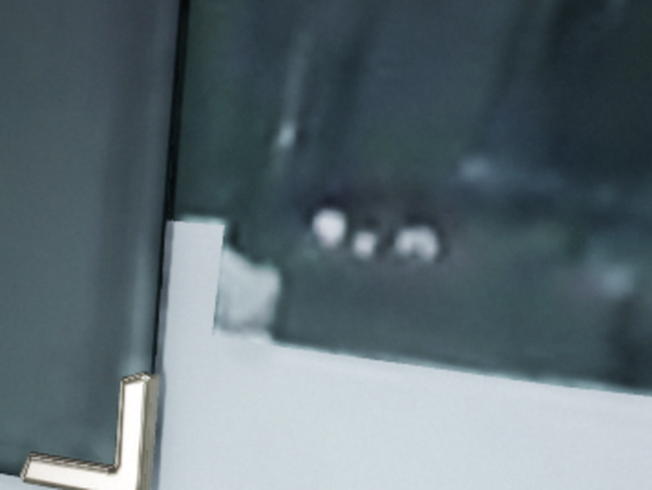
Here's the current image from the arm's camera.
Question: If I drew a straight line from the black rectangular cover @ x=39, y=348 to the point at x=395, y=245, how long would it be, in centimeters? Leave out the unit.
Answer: 8

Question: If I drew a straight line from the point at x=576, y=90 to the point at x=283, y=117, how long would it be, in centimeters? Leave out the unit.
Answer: 6

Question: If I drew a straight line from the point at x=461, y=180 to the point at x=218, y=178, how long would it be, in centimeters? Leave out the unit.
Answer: 5

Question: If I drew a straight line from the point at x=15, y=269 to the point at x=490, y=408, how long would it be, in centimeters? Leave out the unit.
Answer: 10

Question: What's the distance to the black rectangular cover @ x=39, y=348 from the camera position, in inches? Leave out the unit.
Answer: 10

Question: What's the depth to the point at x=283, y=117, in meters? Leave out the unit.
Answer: 0.24

